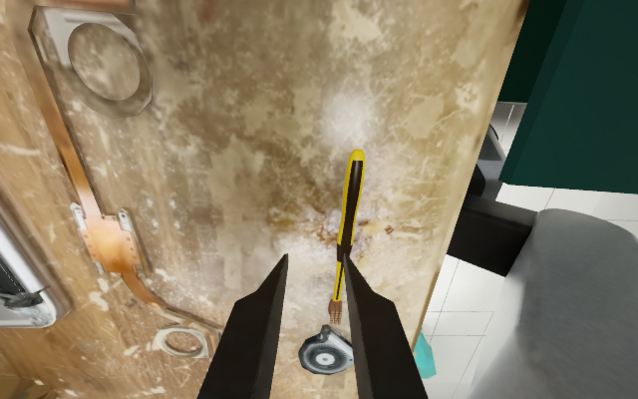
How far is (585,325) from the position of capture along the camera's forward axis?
0.224m

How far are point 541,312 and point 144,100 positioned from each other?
37.9 cm

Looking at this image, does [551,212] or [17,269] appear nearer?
[17,269]

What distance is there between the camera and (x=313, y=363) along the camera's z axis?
0.702 feet

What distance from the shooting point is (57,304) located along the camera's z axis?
17.7 cm

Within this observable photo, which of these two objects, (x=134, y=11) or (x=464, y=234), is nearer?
(x=134, y=11)

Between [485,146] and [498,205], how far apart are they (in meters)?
0.183

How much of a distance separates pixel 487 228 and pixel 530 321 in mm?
306

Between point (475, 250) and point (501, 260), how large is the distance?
0.050 m

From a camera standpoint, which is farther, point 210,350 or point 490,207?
point 490,207

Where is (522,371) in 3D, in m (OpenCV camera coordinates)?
(0.180, 0.152, 0.202)

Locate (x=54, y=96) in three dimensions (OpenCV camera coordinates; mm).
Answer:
(-139, -54, 120)

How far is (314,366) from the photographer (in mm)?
216

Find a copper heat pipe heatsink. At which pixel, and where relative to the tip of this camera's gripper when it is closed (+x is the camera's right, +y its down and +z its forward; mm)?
(122, 249), offset (-136, 8, 52)

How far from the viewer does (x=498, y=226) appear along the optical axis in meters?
0.473

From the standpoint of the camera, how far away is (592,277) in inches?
11.46

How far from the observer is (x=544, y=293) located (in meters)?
0.259

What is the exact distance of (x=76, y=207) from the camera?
0.147 meters

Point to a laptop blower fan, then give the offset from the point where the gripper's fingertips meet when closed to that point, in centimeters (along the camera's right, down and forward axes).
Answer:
(334, 348), offset (1.5, 10.7, 9.7)
